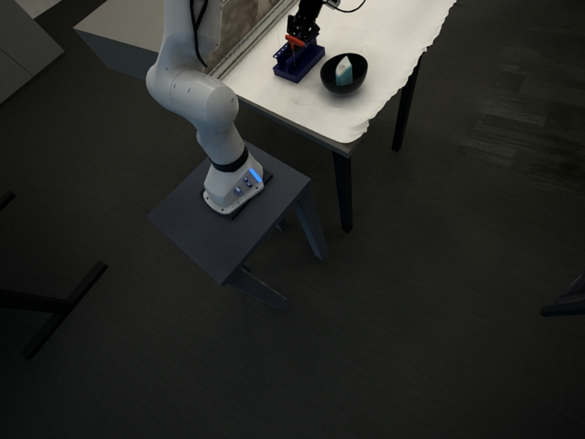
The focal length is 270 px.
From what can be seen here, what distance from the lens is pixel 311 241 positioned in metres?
1.339

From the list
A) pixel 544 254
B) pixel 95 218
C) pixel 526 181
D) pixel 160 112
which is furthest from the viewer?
pixel 160 112

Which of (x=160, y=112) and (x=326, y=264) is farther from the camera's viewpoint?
(x=160, y=112)

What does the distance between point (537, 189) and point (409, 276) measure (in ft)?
3.034

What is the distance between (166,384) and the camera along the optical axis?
1.482 metres

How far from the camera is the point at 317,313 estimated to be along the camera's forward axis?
146.3 centimetres

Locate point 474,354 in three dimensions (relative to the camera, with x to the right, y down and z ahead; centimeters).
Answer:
(86.8, 64.3, 122.3)

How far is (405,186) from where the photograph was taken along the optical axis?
1.665m

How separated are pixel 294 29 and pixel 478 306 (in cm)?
149.4

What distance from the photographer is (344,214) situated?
1400mm

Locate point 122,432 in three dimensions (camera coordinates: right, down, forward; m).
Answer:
(-0.867, 1.092, 1.432)

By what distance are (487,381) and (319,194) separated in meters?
1.298

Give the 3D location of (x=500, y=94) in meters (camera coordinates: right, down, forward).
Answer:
(1.476, -0.885, 1.807)

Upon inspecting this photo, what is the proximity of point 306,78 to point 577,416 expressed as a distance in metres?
1.788

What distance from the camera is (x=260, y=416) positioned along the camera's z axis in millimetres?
1320

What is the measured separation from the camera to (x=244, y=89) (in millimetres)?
1099

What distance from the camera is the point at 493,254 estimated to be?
138.6cm

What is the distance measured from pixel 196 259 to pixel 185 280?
0.975m

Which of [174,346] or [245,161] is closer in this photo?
[245,161]

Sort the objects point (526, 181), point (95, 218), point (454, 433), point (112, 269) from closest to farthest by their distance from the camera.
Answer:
point (454, 433)
point (526, 181)
point (112, 269)
point (95, 218)

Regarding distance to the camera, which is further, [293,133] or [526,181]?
[293,133]

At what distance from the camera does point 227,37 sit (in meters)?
1.127

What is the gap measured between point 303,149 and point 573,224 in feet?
5.419
